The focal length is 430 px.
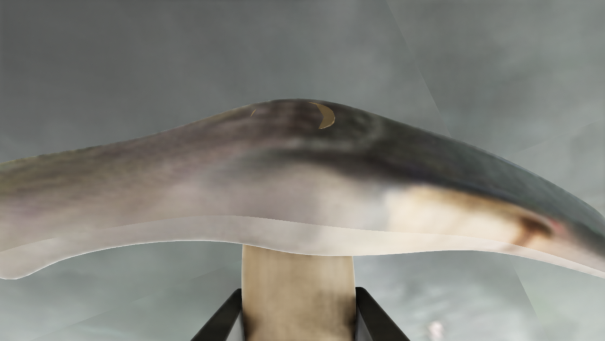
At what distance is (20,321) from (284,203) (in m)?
0.240

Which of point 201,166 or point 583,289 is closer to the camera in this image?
point 201,166

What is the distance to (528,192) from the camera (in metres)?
0.076

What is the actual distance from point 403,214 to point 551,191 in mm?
36

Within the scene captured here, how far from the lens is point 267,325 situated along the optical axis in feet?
0.295

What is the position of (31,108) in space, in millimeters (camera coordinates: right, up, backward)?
(-101, 23, -160)

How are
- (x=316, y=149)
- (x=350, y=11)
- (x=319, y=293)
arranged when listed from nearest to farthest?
(x=316, y=149), (x=319, y=293), (x=350, y=11)

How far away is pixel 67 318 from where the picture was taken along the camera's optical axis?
23.2 cm

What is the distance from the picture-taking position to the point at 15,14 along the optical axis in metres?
0.140

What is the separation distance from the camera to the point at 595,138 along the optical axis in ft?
0.547

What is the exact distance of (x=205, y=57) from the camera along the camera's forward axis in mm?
148

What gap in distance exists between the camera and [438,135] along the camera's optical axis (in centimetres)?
7.9

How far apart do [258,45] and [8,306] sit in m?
0.199

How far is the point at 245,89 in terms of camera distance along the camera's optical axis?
6.11 inches

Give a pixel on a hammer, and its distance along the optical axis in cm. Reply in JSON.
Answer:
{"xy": [300, 160], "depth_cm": 6.3}

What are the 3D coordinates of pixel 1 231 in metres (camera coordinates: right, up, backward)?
(-0.051, -0.010, -0.072)

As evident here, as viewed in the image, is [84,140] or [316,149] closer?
[316,149]

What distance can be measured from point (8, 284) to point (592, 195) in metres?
0.279
